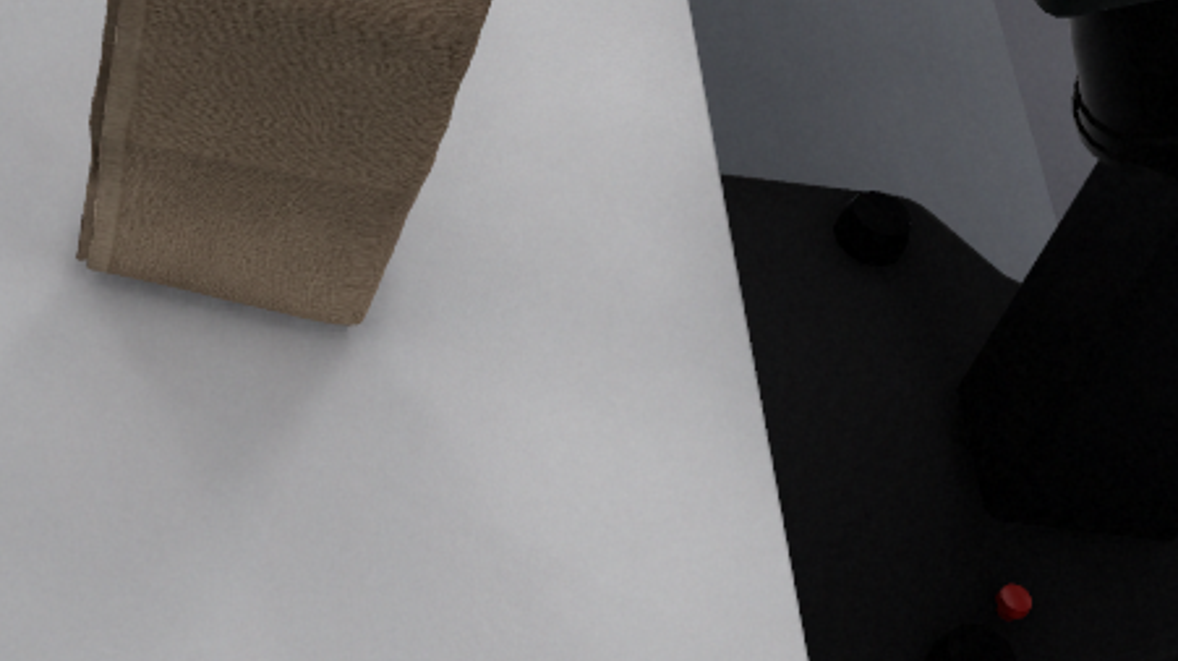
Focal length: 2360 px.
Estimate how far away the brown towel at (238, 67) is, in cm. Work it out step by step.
True size: about 16.8 cm
Edge pixels: (102, 36), (451, 116)
Size in the image = sqrt((451 - 102)^2 + (116 - 36)^2) = 358 px
Depth = focal length * true size / size in the image = 2360 * 16.8 / 358 = 110.7 cm
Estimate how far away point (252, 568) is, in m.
1.24
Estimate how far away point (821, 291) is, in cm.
214.1
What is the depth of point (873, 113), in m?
2.81
